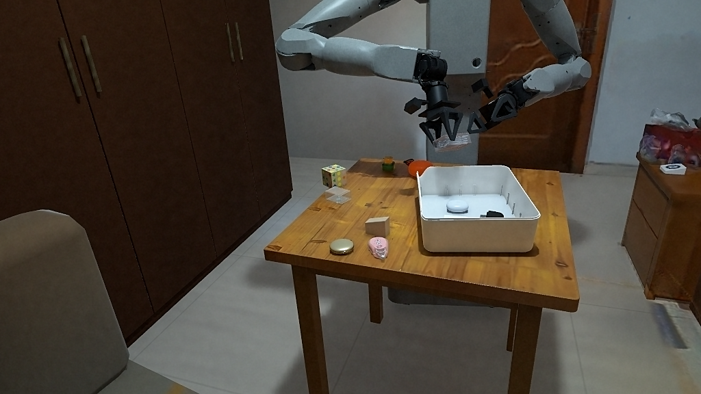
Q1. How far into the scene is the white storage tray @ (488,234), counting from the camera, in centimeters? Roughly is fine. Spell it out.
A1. ninety centimetres

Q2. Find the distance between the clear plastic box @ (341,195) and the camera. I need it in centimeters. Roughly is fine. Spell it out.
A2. one hundred twenty centimetres

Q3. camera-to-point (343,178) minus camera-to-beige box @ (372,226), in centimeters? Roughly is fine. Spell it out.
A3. thirty centimetres

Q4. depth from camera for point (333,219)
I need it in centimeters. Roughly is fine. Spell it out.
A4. one hundred twelve centimetres

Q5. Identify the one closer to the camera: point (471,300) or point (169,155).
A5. point (471,300)

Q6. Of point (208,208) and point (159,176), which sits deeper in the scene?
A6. point (208,208)

